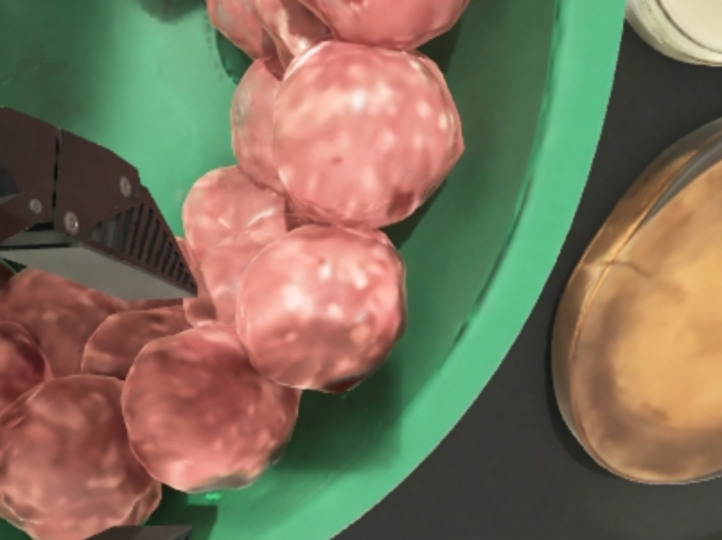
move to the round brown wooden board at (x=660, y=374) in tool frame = right 24 centimeters, then up 2 centimeters, then forward 18 centimeters
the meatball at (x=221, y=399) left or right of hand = right
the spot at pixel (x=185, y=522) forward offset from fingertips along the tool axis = 5 centimeters
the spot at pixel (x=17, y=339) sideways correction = left 10 centimeters
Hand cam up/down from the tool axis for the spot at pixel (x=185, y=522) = down
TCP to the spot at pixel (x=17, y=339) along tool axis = 4 centimeters
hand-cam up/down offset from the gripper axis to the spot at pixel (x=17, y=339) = up 3 centimeters
